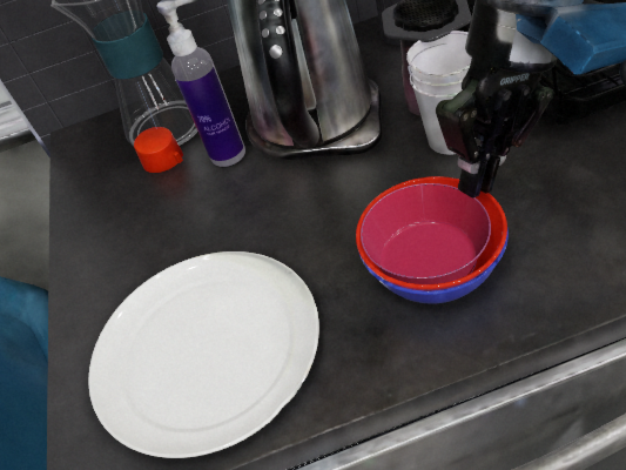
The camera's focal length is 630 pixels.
Calculate the distance from the white plate seen at (x=166, y=342) to the purple pump bottle seen at (x=196, y=91).
Answer:
~281 millimetres
how far away is the white plate seen at (x=166, y=342) from the camera in this shot
Answer:
~627 millimetres
is the point at (x=616, y=347) more distant from the lens than the purple pump bottle seen at (x=196, y=91)
True or false?
Answer:
False
How far away from the viewer does the point at (x=351, y=195) sit?
Answer:
~717 millimetres
Distance from camera: which is greater, the point at (x=277, y=193) or the point at (x=476, y=350)?
Answer:
The point at (x=277, y=193)
